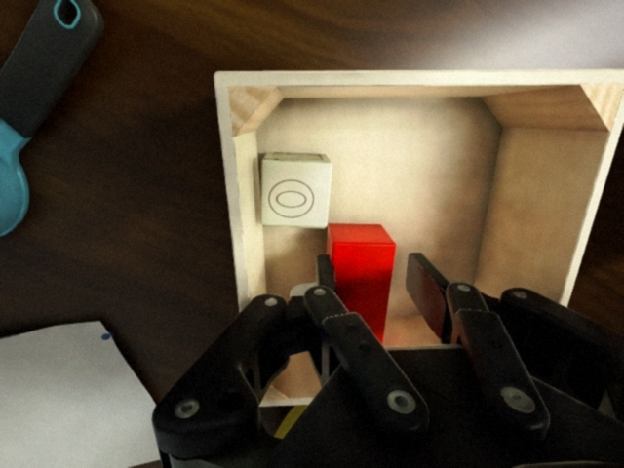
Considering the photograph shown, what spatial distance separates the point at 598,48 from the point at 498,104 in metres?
0.060

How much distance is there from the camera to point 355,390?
0.269 ft

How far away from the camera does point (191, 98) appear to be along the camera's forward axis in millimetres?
154

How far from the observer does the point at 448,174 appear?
0.549ft

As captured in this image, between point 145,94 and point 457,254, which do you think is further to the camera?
point 457,254

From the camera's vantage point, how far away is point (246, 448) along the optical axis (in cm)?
7.4

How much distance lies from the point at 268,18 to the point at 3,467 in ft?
1.101

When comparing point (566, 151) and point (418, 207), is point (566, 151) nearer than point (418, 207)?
Yes

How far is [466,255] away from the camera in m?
0.184

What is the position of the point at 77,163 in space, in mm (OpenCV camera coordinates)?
(-118, -35, 162)

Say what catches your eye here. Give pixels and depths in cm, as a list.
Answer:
- wooden block (309, 187): 13.7 cm

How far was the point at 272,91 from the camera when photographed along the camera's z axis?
9.7cm

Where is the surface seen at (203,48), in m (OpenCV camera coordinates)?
(-0.049, -0.084, 0.147)

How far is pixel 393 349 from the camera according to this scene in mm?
98

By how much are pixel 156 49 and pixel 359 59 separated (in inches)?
3.65

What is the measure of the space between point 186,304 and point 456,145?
6.85 inches

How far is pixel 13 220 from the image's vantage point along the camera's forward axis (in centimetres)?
16.4

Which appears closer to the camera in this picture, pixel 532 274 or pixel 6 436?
pixel 532 274
